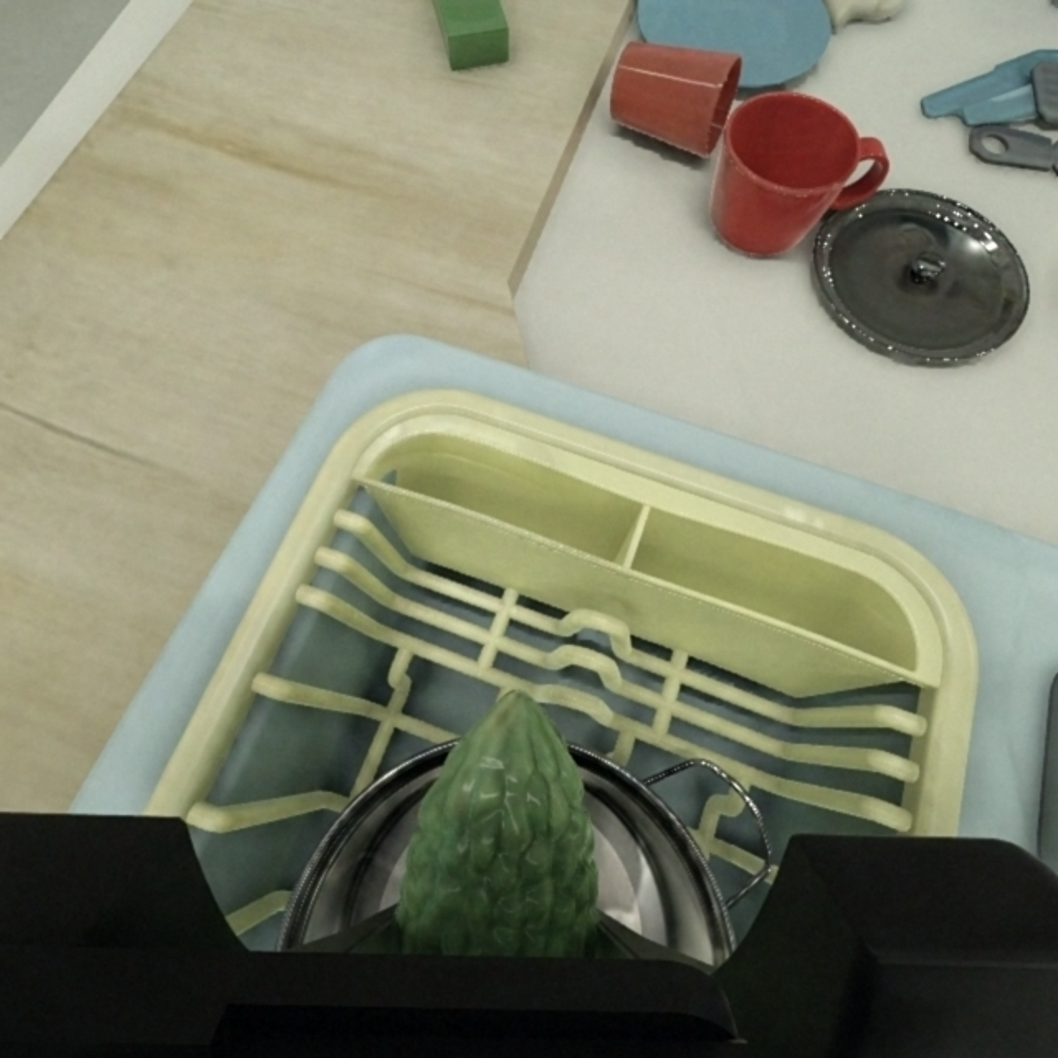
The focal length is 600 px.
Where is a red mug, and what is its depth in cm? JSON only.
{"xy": [799, 156], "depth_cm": 27.9}
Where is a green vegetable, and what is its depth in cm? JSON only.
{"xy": [498, 875], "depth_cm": 10.4}
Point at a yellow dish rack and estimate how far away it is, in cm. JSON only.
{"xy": [667, 571], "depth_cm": 15.9}
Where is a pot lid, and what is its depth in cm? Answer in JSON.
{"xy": [911, 242], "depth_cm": 28.4}
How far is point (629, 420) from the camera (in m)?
0.145
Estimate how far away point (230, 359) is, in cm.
24.8
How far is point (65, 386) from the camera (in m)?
0.243
